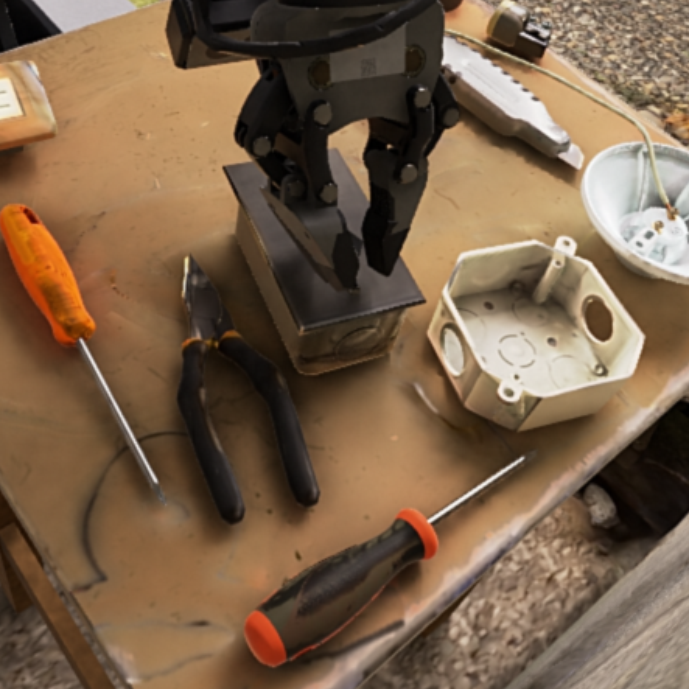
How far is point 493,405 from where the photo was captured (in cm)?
43.8

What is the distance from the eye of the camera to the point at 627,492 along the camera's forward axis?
4.122ft

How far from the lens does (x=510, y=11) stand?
61.9 cm

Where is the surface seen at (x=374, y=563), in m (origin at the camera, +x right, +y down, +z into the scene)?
(0.011, 0.089, 0.369)

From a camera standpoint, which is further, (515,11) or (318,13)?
(515,11)

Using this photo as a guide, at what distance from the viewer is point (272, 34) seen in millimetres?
329

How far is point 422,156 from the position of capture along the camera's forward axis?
1.230 ft

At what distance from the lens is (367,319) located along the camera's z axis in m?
0.419

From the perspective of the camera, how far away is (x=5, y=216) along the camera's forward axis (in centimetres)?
43.7

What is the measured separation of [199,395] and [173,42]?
0.175 m

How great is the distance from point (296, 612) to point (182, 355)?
138 millimetres

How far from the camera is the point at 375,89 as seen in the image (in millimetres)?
352

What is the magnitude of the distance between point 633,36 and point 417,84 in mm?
1948

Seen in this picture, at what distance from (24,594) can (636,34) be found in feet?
5.983

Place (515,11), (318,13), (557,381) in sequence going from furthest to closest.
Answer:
(515,11)
(557,381)
(318,13)

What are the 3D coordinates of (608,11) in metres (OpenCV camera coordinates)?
(0.634, -0.802, 2.133)
